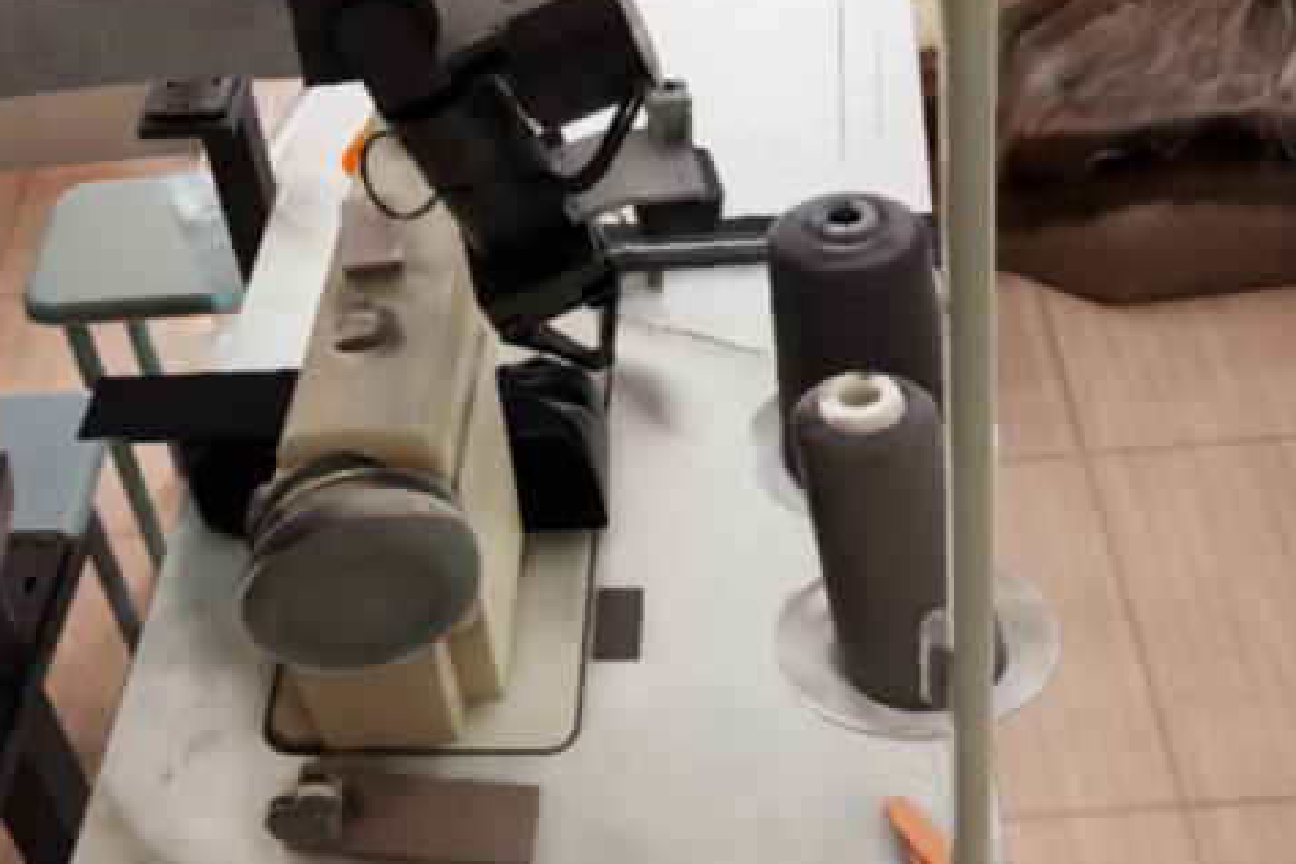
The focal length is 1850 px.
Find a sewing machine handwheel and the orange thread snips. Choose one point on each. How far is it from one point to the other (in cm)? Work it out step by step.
Sewing machine handwheel: at (359, 523), depth ~ 89.1 cm
Orange thread snips: at (922, 854), depth ~ 96.9 cm
Difference in the image plane ~ 33.7 cm
Depth difference = 96.9 - 89.1 = 7.8 cm
Distance = sqrt(difference in the image plane**2 + depth difference**2) = sqrt(33.7**2 + 7.8**2) = 34.6 cm
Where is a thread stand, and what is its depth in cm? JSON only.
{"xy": [966, 91], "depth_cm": 54.9}
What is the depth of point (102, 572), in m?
2.030
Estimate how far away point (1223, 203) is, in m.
2.394
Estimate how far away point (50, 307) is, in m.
2.009
